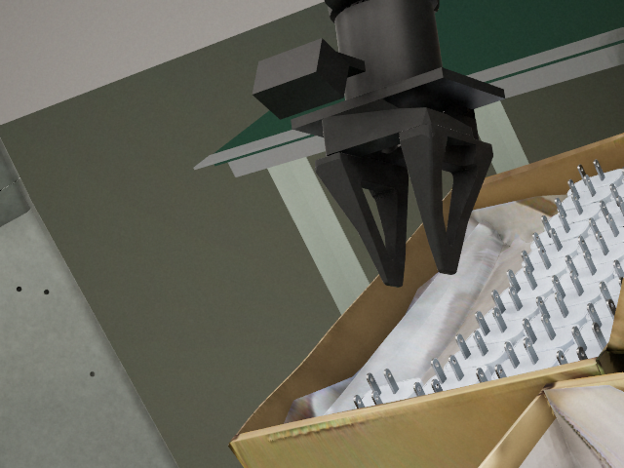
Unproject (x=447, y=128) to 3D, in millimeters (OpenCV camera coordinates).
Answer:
(73, -57, 885)

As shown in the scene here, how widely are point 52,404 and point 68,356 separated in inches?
1.58

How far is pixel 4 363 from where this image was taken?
128.3 centimetres

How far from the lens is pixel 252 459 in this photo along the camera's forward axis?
97.7 centimetres

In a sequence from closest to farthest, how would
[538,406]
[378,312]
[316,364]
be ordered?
[538,406], [316,364], [378,312]

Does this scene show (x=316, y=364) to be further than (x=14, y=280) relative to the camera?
No

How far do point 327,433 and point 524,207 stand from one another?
368 mm

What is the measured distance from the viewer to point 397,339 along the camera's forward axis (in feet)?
3.680

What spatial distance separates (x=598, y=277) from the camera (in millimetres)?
1001

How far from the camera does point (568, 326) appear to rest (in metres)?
0.952

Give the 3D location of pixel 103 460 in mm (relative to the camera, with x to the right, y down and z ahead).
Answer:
(-167, 181, 1316)

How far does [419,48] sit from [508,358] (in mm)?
192

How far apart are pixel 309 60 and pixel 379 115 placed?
2.91 inches

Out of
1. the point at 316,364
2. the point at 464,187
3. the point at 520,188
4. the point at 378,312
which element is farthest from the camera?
the point at 520,188

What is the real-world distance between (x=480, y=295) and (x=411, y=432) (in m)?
0.298

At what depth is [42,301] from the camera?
1.286 metres

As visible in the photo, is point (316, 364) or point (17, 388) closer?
point (316, 364)

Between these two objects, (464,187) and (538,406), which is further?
(464,187)

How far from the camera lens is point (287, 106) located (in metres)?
0.858

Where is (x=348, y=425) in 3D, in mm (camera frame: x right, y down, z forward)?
(21, 109, 933)

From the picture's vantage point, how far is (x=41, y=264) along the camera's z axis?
1282mm

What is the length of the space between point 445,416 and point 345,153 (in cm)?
15.5

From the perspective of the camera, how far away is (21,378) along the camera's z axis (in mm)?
1289
